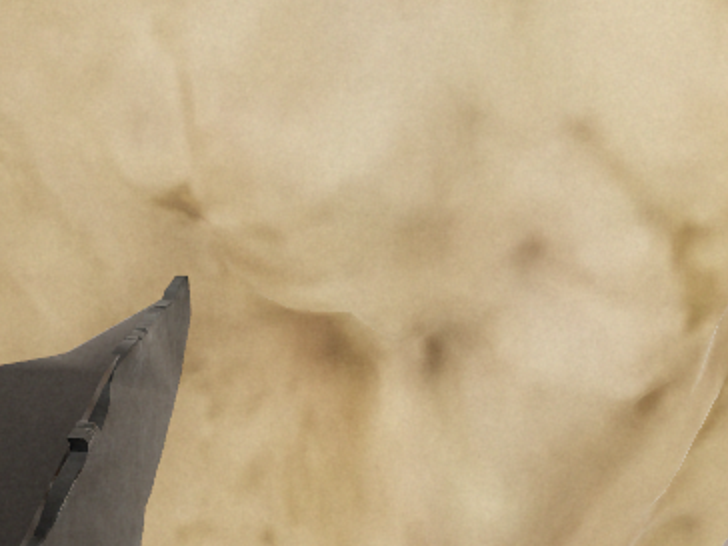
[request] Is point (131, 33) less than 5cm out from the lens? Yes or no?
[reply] No.
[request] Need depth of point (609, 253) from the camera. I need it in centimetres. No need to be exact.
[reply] Roughly 13cm.
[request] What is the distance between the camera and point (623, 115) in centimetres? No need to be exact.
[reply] Roughly 13cm.
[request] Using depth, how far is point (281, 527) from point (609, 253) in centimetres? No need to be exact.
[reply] Roughly 5cm.
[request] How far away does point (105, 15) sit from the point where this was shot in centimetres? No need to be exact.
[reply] Roughly 13cm.
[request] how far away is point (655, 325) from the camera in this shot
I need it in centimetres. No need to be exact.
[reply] Roughly 13cm.
